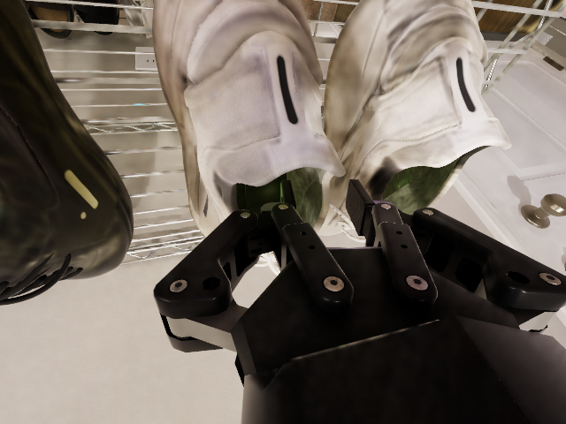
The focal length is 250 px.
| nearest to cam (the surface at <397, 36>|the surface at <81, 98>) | The surface at <397, 36> |
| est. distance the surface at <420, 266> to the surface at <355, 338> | 0.03m |
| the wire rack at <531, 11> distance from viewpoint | 0.20m |
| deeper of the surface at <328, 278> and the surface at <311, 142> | The surface at <311, 142> |
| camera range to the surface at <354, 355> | 0.04m |
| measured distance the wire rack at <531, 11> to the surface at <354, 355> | 0.31m |
